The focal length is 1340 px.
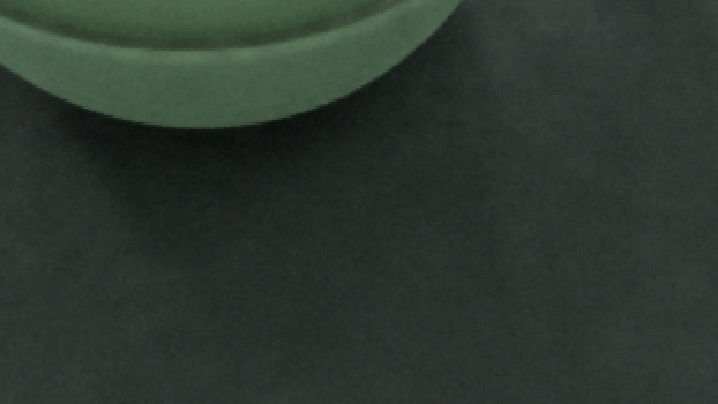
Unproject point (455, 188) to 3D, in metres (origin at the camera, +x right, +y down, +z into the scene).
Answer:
(0.020, -0.003, 0.275)

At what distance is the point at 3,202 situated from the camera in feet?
0.88

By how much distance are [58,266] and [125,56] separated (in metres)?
0.06

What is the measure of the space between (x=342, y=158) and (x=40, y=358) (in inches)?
2.87

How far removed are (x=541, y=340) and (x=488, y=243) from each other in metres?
0.02

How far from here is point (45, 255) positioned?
263 millimetres

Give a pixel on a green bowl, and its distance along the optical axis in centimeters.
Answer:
[190, 91], 23.4 centimeters

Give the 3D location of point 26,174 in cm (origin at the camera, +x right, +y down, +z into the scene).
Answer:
(-6.7, -0.6, 27.3)

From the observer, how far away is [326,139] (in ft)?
0.92

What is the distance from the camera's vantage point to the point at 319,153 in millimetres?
279

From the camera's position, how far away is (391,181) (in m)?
0.28

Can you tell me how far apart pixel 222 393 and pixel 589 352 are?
0.07 meters

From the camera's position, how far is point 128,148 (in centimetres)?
27.8

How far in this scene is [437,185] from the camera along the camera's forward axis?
276 mm

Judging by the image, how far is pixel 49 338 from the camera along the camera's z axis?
253 millimetres
